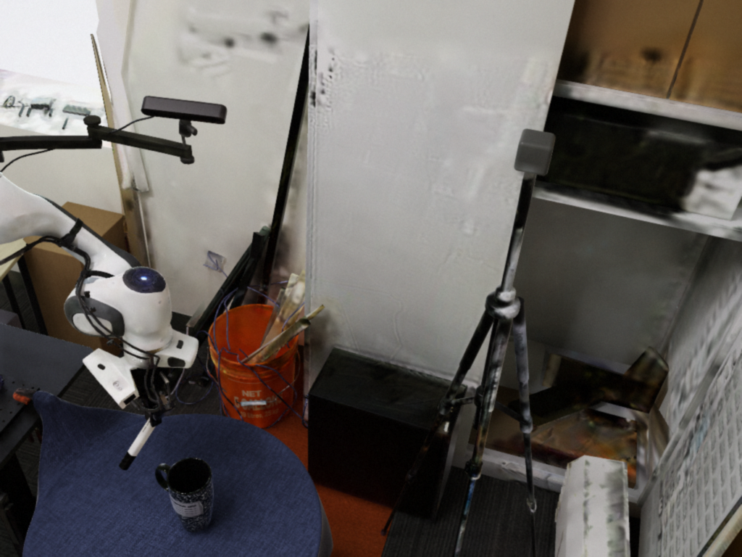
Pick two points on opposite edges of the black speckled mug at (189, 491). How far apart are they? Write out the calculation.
Actual size: about 9.3 cm
Endpoints: (171, 502), (212, 480)
Size in the image = sqrt((212 - 171)^2 + (502 - 480)^2) = 47 px
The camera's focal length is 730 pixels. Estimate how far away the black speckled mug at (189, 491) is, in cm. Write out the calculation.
Depth = focal length * actual size / size in the image = 730 * 9.3 / 47 = 144.4 cm
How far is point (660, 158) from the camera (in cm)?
175.1
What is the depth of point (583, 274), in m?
2.735
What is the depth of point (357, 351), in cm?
235.7
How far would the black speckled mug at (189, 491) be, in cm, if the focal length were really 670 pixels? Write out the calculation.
Depth = focal length * actual size / size in the image = 670 * 9.3 / 47 = 132.6 cm
